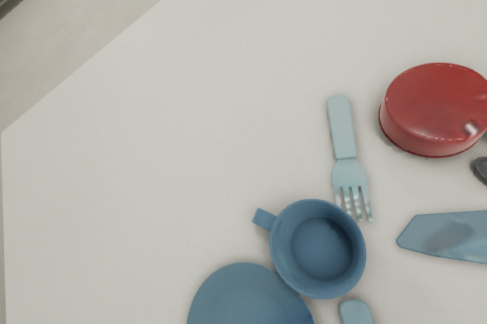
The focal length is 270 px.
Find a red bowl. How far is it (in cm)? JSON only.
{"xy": [439, 122], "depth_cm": 18.3}
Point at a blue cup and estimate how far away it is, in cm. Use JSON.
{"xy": [308, 227], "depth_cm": 21.2}
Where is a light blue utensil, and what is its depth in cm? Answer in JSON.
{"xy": [350, 313], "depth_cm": 17.9}
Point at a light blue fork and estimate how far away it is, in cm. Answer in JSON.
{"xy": [353, 177], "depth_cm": 21.4}
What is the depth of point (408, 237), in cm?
18.5
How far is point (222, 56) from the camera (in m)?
0.33
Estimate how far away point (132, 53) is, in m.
0.40
